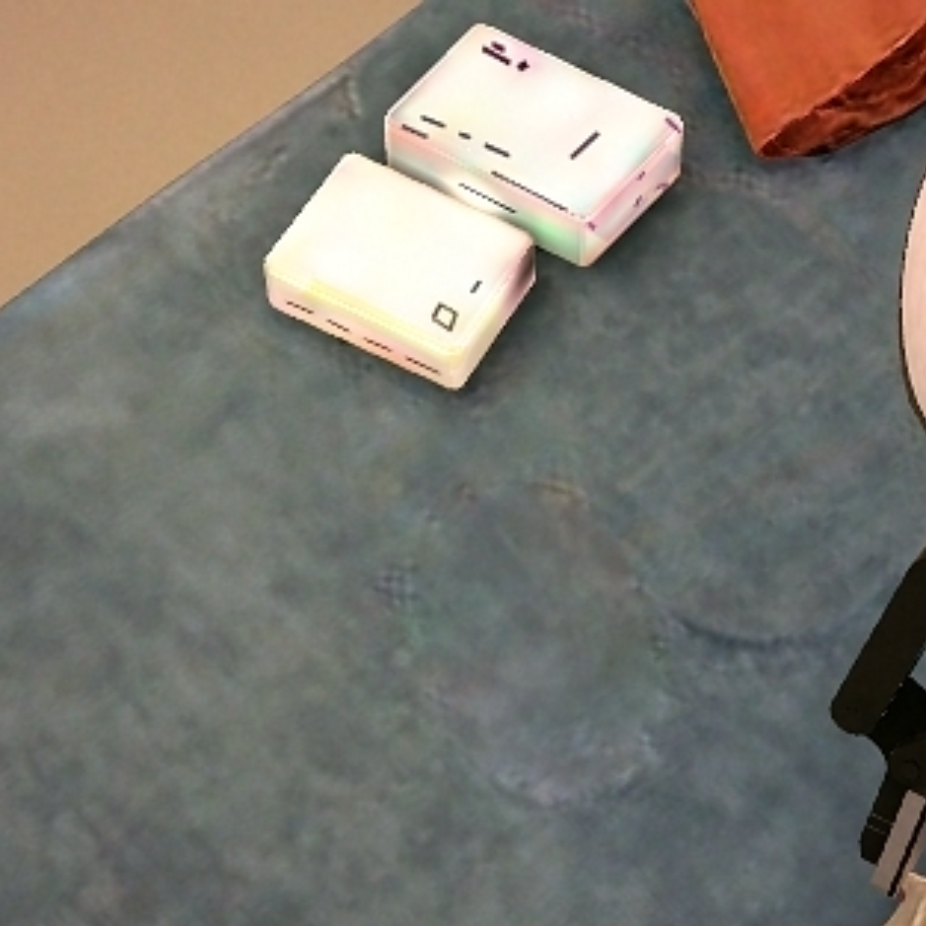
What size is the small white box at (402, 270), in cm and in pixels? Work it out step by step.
Physical span ≈ 7.4 cm
Edge pixels: (296, 221), (508, 319)
Apparent span = √((508 − 296)² + (319 − 221)²) = 234 px
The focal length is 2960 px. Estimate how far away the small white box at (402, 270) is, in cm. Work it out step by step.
Distance from the camera = focal length × physical span ÷ apparent span = 2960 × 7.4 ÷ 234 = 93.6 cm
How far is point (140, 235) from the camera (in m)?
0.96
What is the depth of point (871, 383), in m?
0.92
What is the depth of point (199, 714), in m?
0.87
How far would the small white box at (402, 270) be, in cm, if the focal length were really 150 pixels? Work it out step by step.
Distance from the camera = focal length × physical span ÷ apparent span = 150 × 7.4 ÷ 234 = 4.7 cm
